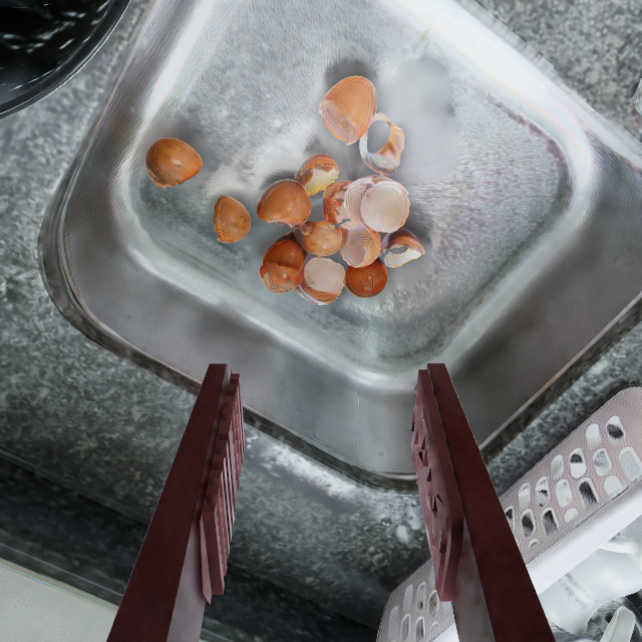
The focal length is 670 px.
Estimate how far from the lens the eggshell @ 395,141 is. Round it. Roughly 57 cm.
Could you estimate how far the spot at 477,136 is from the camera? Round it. Looks like 57 cm.
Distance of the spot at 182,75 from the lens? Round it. Roughly 54 cm.
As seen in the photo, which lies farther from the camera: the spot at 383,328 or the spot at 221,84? The spot at 383,328 lies farther out.
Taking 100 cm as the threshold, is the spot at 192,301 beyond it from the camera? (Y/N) N
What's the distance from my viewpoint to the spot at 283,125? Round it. 57 cm, roughly.
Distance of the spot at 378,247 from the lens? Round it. That's 59 cm.
